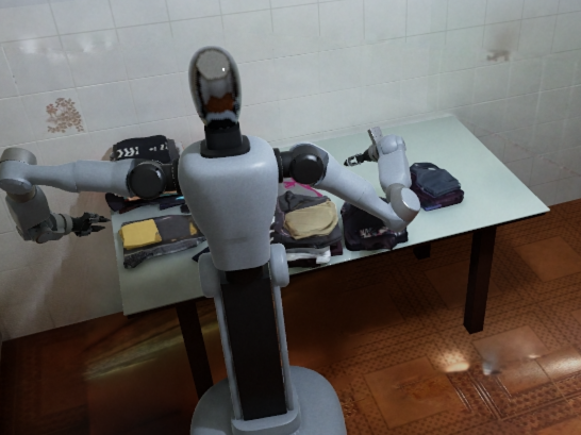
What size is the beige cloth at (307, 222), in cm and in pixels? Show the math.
Real span ≈ 20.4 cm
Edges: (285, 229), (338, 215)
Span in pixels = sqrt((338 - 285)^2 + (229 - 215)^2) = 55 px
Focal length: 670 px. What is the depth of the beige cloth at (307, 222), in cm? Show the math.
Depth = focal length * real span / span in pixels = 670 * 20.4 / 55 = 248.5 cm
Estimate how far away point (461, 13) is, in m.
3.036
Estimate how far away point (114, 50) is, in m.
2.568
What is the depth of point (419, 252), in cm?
355.7
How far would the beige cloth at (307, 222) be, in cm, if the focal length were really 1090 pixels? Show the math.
Depth = focal length * real span / span in pixels = 1090 * 20.4 / 55 = 404.3 cm
